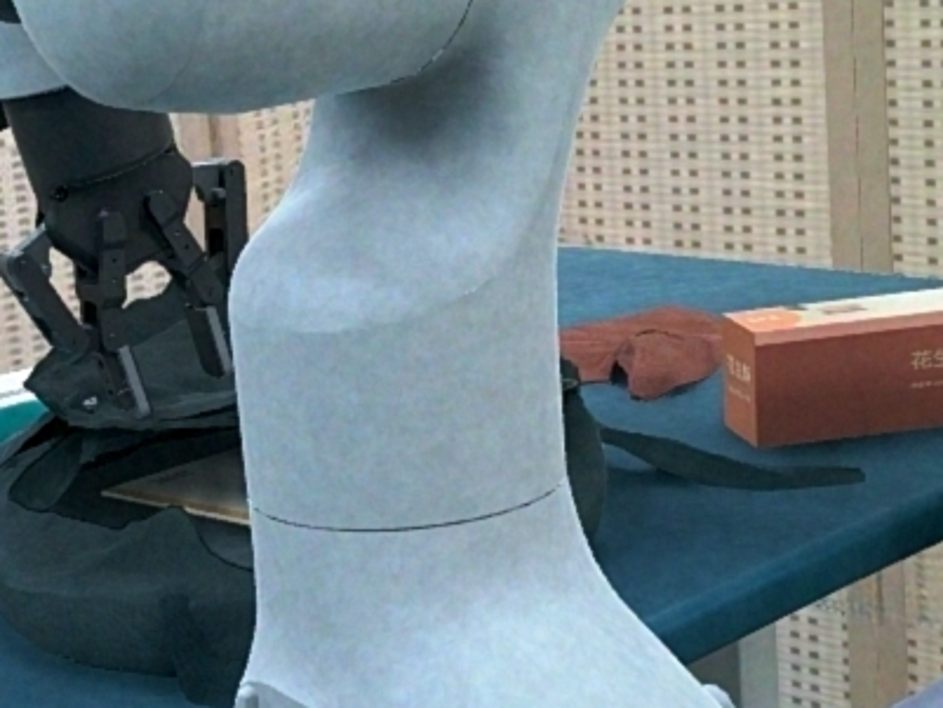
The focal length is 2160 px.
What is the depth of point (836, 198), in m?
2.148
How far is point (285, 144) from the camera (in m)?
2.156
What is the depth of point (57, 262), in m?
2.043
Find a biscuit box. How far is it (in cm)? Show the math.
Pixel: (812, 391)
Opposite edges: (842, 298), (858, 434)
Span in pixels = √((858 - 842)² + (434 - 298)²) = 137 px
True span ≈ 8.1 cm
Depth = focal length × true span / span in pixels = 2160 × 8.1 / 137 = 127.7 cm
